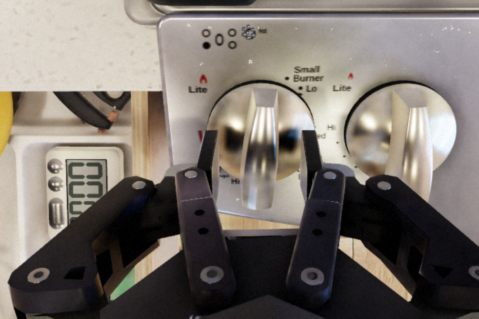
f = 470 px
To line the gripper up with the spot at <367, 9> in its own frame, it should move 5.1 cm right and 5.8 cm up.
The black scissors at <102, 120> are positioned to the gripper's left.
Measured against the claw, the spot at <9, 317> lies left.
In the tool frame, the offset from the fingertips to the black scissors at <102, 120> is 12.5 cm left, 5.1 cm down and 13.6 cm forward.
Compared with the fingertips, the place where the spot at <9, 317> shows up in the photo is lower.
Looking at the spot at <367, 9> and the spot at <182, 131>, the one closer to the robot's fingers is the spot at <182, 131>.
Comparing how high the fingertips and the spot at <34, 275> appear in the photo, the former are higher.
